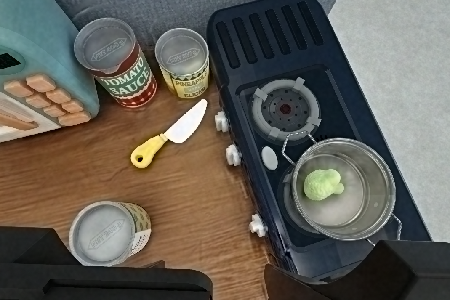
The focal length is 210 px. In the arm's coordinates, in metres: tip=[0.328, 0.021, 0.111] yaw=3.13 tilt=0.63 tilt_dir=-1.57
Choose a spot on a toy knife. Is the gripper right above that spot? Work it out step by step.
Toy knife: at (175, 133)
Where the gripper would land: (215, 242)
Error right in the image ≈ -0.062 m
Error up in the image ≈ 0.142 m
Image right, in the arm's axes = (cos(yaw), sin(yaw)) = (cos(3.13), sin(3.13)) = (-1.000, 0.012)
Image up, in the arm's axes = (-sin(yaw), cos(yaw)) = (-0.012, -1.000)
Move = error right × image right + error up × image up = -0.062 × (-1.000, 0.012) + 0.142 × (-0.012, -1.000) = (0.060, -0.143) m
Target = tip + move = (0.328, 0.021) + (0.060, -0.143) = (0.388, -0.122) m
Length of the move = √(0.060² + (-0.143)²) = 0.155 m
Lined up (within 0.02 m)? 0.155 ≥ 0.02, so no
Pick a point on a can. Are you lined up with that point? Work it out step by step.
Can: at (139, 213)
Where the gripper would land: (215, 242)
Error right in the image ≈ -0.091 m
Error up in the image ≈ 0.034 m
Image right, in the arm's axes = (cos(yaw), sin(yaw)) = (cos(3.13), sin(3.13)) = (-1.000, 0.012)
Image up, in the arm's axes = (-sin(yaw), cos(yaw)) = (-0.012, -1.000)
Move = error right × image right + error up × image up = -0.091 × (-1.000, 0.012) + 0.034 × (-0.012, -1.000) = (0.091, -0.035) m
Target = tip + move = (0.328, 0.021) + (0.091, -0.035) = (0.419, -0.014) m
Length of the move = √(0.091² + (-0.035)²) = 0.097 m
Lined up (within 0.02 m)? 0.097 ≥ 0.02, so no
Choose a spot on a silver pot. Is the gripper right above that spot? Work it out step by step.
Silver pot: at (371, 203)
Where the gripper would land: (215, 242)
Error right in the image ≈ 0.160 m
Error up in the image ≈ 0.054 m
Image right, in the arm's axes = (cos(yaw), sin(yaw)) = (cos(3.13), sin(3.13)) = (-1.000, 0.012)
Image up, in the arm's axes = (-sin(yaw), cos(yaw)) = (-0.012, -1.000)
Move = error right × image right + error up × image up = 0.160 × (-1.000, 0.012) + 0.054 × (-0.012, -1.000) = (-0.161, -0.052) m
Target = tip + move = (0.328, 0.021) + (-0.161, -0.052) = (0.167, -0.031) m
Length of the move = √((-0.161)² + (-0.052)²) = 0.169 m
Lined up (within 0.02 m)? 0.169 ≥ 0.02, so no
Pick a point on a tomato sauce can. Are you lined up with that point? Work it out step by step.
Tomato sauce can: at (133, 89)
Where the gripper would land: (215, 242)
Error right in the image ≈ -0.111 m
Error up in the image ≈ 0.185 m
Image right, in the arm's axes = (cos(yaw), sin(yaw)) = (cos(3.13), sin(3.13)) = (-1.000, 0.012)
Image up, in the arm's axes = (-sin(yaw), cos(yaw)) = (-0.012, -1.000)
Move = error right × image right + error up × image up = -0.111 × (-1.000, 0.012) + 0.185 × (-0.012, -1.000) = (0.109, -0.186) m
Target = tip + move = (0.328, 0.021) + (0.109, -0.186) = (0.437, -0.165) m
Length of the move = √(0.109² + (-0.186)²) = 0.216 m
Lined up (within 0.02 m)? 0.216 ≥ 0.02, so no
